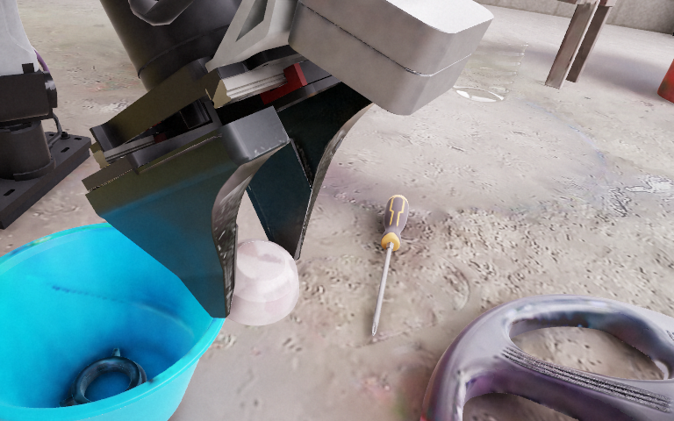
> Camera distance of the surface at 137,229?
178 mm.
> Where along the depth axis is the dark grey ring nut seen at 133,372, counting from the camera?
336 mm.
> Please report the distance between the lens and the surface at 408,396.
369 mm.
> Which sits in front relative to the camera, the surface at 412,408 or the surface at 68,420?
The surface at 68,420.
